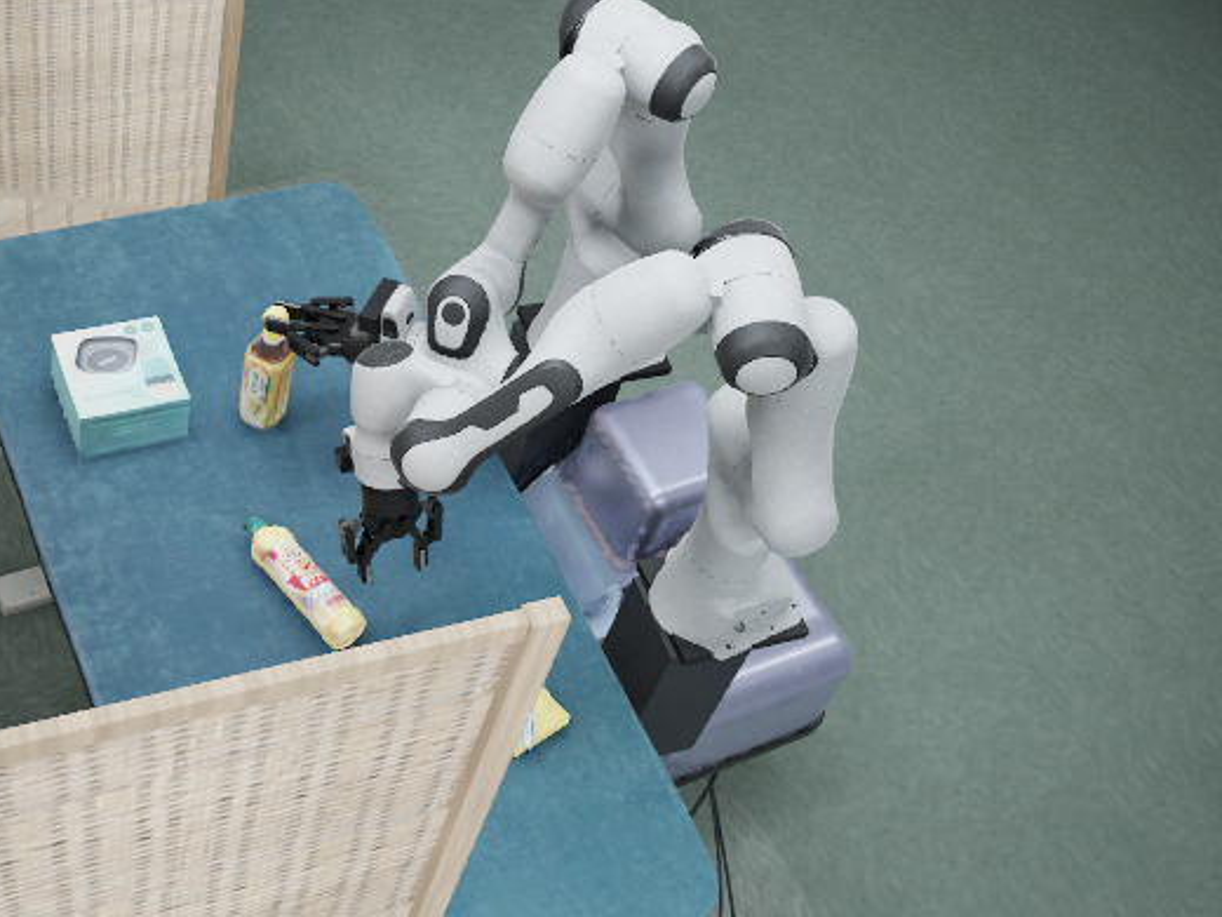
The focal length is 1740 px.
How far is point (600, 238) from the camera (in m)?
2.551
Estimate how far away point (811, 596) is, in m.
3.004
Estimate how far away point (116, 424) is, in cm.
242.6
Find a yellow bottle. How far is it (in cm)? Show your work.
Position in the image: (273, 556)
Edge pixels: (257, 531), (354, 639)
Apparent span = sqrt((354 - 257)**2 + (639 - 531)**2) = 145 px
True span ~ 20.2 cm
Depth = focal length * true span / apparent span = 1740 * 20.2 / 145 = 242.4 cm
